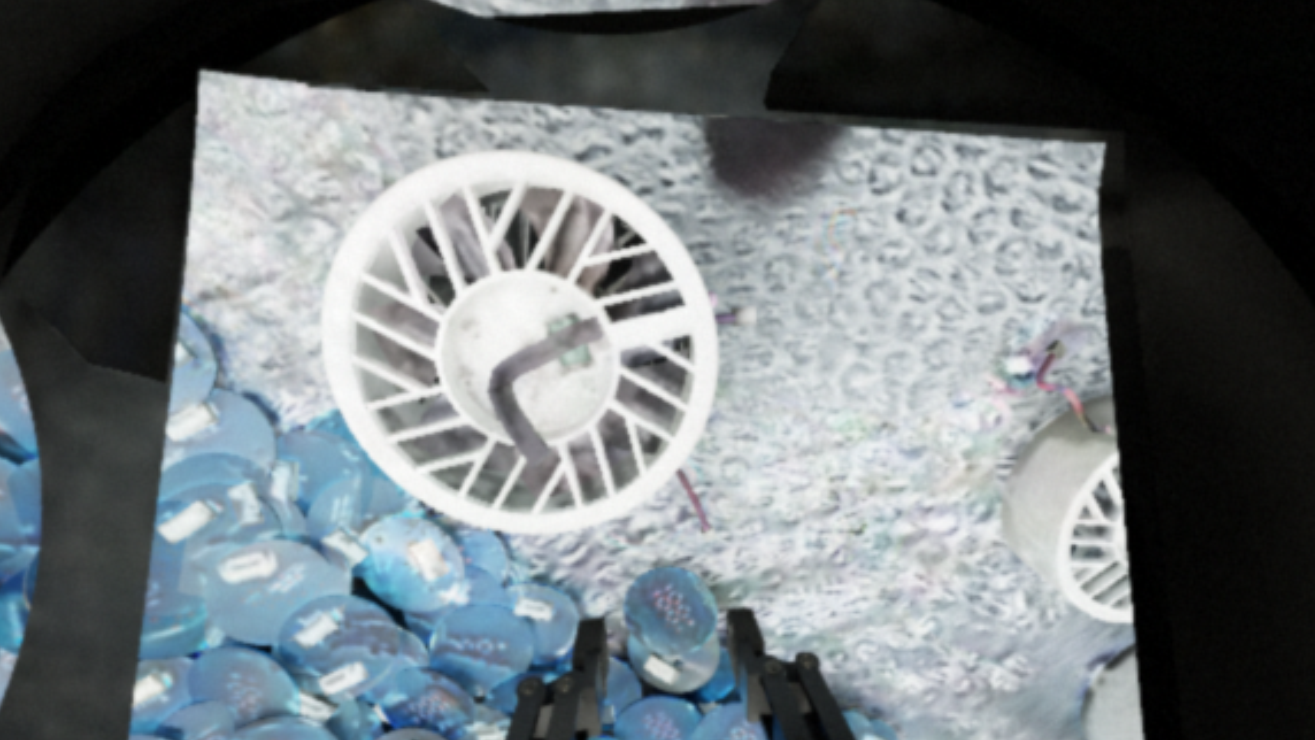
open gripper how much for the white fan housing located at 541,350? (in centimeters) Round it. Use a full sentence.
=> To fit around the white fan housing located at 541,350, the fingers should spread 7 cm.
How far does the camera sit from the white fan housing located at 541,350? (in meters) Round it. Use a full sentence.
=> Relative to the camera, the white fan housing located at 541,350 sits at a depth of 0.10 m.
